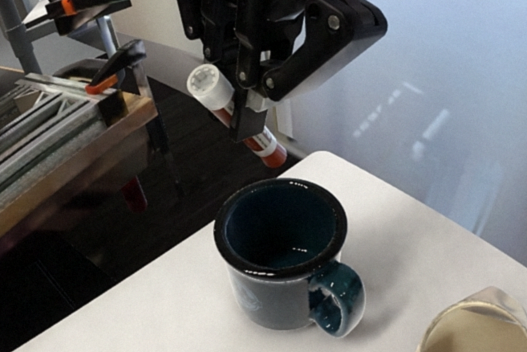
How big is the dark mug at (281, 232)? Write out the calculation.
Actual span ~ 12.9 cm
Edge pixels: (268, 179), (304, 326)
Apparent span = sqrt((304 - 268)**2 + (326 - 179)**2) = 151 px
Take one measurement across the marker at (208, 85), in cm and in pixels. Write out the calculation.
Actual span ~ 3.0 cm
Edge pixels: (192, 70), (233, 108)
Apparent span = sqrt((233 - 192)**2 + (108 - 70)**2) = 56 px
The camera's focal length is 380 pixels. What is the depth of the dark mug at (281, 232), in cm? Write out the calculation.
Distance = focal length * actual span / apparent span = 380 * 12.9 / 151 = 32.5 cm
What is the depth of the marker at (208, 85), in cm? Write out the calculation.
Distance = focal length * actual span / apparent span = 380 * 3.0 / 56 = 20.4 cm
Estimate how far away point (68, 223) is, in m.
0.48
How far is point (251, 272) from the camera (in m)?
0.25
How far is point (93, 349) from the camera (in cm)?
32.8
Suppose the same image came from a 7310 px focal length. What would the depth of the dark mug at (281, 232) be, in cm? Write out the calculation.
Distance = focal length * actual span / apparent span = 7310 * 12.9 / 151 = 624.5 cm
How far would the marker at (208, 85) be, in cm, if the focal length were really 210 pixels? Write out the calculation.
Distance = focal length * actual span / apparent span = 210 * 3.0 / 56 = 11.2 cm
